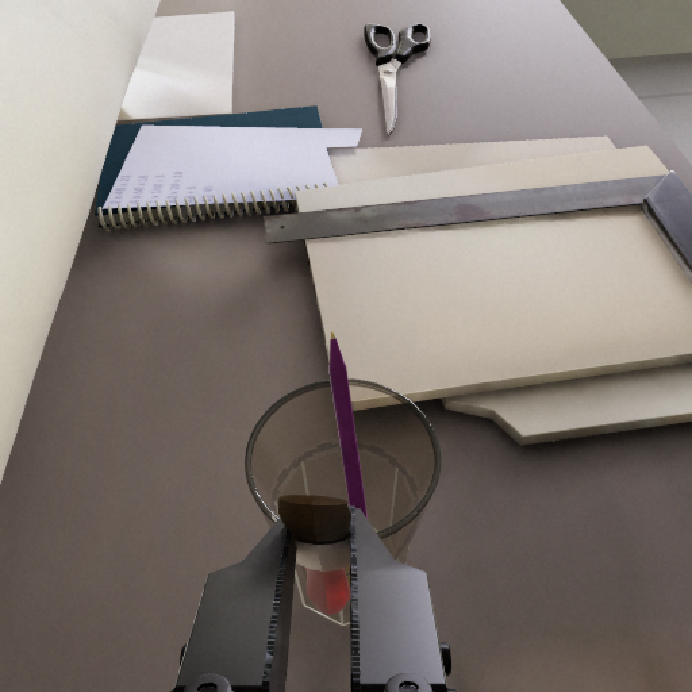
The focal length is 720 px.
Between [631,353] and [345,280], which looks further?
[345,280]

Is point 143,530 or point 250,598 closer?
point 250,598

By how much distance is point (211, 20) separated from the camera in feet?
2.92

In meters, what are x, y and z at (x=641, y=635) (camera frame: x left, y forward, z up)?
(-0.158, 0.384, -0.155)

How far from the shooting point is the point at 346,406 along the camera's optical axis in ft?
1.14

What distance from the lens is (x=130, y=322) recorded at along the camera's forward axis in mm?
552

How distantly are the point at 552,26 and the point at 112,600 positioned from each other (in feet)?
2.67

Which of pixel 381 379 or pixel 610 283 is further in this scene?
pixel 610 283

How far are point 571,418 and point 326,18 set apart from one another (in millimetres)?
663

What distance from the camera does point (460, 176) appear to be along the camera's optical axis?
0.63 metres

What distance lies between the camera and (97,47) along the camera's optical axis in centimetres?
55.7

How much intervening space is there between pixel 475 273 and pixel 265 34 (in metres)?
0.51

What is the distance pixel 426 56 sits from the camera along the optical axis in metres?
0.84

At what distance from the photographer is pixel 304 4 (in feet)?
3.08

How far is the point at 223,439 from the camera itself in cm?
47.6

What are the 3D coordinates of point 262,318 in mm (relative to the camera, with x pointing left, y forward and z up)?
(64, 552, 21)

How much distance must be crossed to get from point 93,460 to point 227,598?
37.9cm
